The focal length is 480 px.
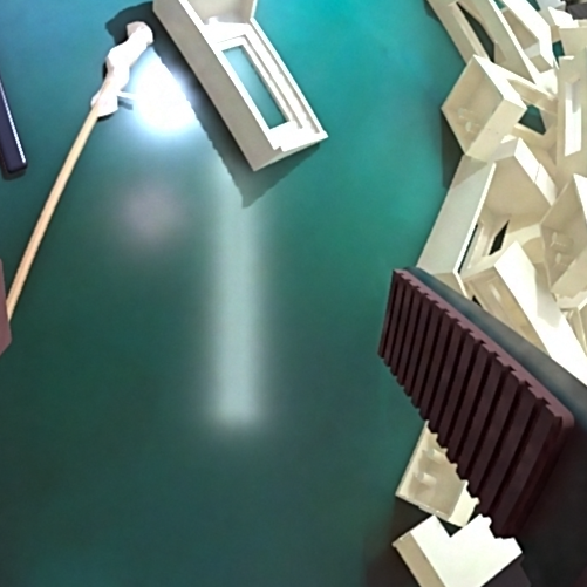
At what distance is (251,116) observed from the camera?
207mm

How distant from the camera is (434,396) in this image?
7.8cm

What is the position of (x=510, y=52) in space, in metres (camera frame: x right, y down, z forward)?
(0.160, -0.175, 0.292)

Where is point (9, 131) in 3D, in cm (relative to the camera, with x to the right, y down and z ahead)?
(-11.6, -7.5, 17.1)

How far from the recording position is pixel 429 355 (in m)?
0.08

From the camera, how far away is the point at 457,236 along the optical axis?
0.26 meters

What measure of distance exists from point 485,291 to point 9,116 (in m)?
0.28

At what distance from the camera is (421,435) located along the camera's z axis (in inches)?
10.91

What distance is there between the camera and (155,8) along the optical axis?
0.687 ft

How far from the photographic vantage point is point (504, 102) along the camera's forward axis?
24.2 centimetres

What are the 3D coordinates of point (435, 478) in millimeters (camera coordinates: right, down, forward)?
(90, 108, 266)

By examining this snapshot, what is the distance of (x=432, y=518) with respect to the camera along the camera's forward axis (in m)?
0.23

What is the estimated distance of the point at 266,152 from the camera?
21.5cm
